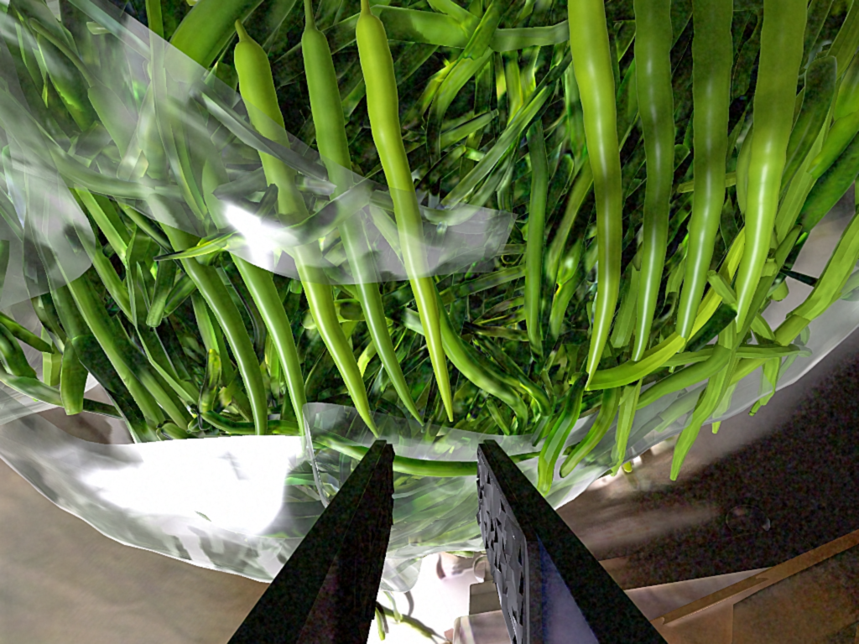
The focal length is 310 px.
What planar nudge makes the fingers point straight at the pale green pepper at pixel <383, 75>?
Move 21 millimeters left and 158 millimeters up.
which direction should the robot hand go, and how much, to face the brown cardboard box at pixel <713, 628> straight on
Go 230 millimeters right and 186 millimeters down.
Across and up/down, how far is the long green pepper at pixel <771, 70> from where the TCP is pointing?
159 millimeters right and 173 millimeters up, roughly.
The spot at pixel <812, 153> is on the left or the right of the end effector?
Hmm, right.
Looking at the image, how far left or right of the fingertips is the spot at pixel <589, 340>?
128 millimeters right, roughly.
Give the distance from the end effector fingertips to the spot at pixel <573, 49>.
190 millimeters in a straight line.
How far forward must the end effector still travel before its fingertips come level with the brown cardboard box at pixel <713, 628>?
I'd say 169 millimeters.
